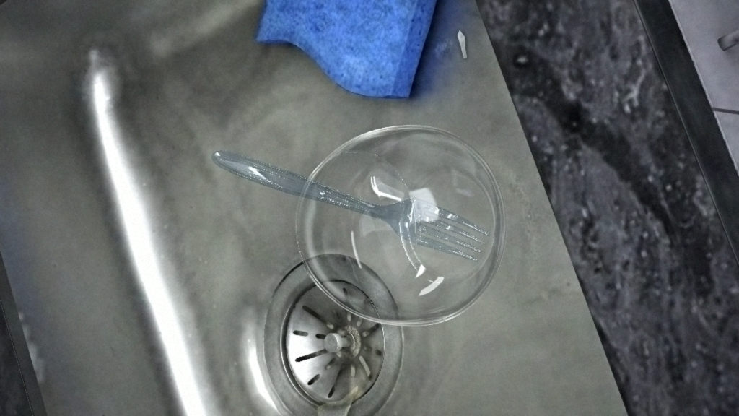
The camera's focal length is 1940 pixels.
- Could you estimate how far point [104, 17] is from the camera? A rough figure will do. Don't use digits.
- Four feet.
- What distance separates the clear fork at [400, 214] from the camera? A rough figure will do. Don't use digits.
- Four feet.
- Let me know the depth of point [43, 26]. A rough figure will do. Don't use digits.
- Four feet.
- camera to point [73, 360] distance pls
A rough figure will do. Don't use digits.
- Four feet.
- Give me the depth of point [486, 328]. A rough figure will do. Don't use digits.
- Four feet.
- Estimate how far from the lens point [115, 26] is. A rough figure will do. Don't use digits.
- Four feet.
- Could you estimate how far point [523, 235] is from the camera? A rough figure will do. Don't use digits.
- Four feet.
